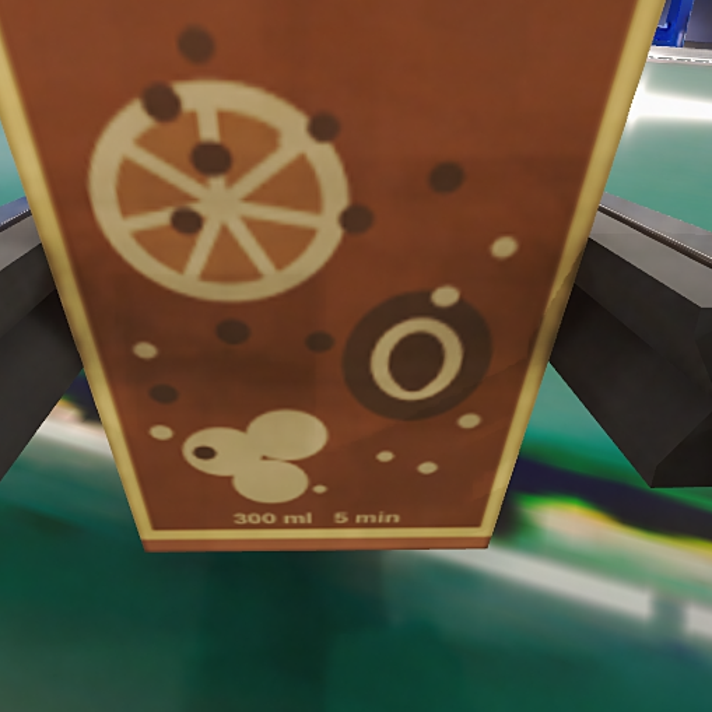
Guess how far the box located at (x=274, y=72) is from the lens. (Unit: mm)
Approx. 68mm.
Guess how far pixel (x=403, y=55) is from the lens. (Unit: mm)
Approx. 67mm.
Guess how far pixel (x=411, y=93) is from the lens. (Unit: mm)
Approx. 70mm.
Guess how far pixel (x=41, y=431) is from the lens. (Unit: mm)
Approx. 193mm.
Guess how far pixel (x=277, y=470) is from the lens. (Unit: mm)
Approx. 109mm.
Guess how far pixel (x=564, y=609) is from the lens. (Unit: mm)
Approx. 152mm.
